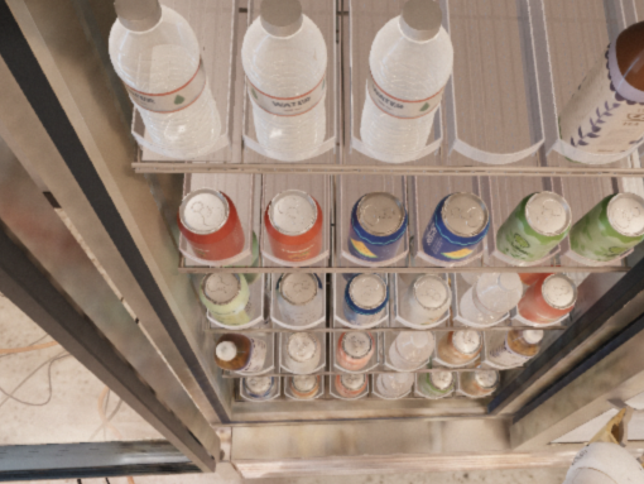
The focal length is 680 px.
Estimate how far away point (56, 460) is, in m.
1.442
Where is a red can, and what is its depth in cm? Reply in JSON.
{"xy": [207, 211], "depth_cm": 74.7}
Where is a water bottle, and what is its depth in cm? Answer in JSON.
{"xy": [148, 47], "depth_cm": 47.5}
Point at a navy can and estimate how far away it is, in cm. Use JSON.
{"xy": [389, 215], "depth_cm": 76.4}
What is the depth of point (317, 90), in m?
0.532
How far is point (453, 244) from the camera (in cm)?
77.4
